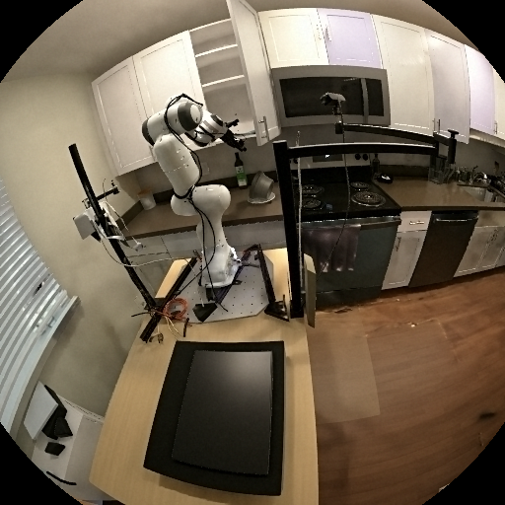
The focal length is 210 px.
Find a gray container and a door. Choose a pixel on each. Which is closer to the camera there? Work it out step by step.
Gray container: pixel (262, 188), depth ~ 134.3 cm
Door: pixel (126, 116), depth ~ 116.5 cm
Depths: 116.5 < 134.3
Answer: door
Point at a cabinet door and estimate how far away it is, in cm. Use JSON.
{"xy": [410, 242], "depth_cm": 125.7}
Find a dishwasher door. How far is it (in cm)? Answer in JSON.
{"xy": [442, 226], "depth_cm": 111.7}
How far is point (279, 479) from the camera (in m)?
0.260
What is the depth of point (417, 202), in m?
1.103
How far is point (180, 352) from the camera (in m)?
0.589
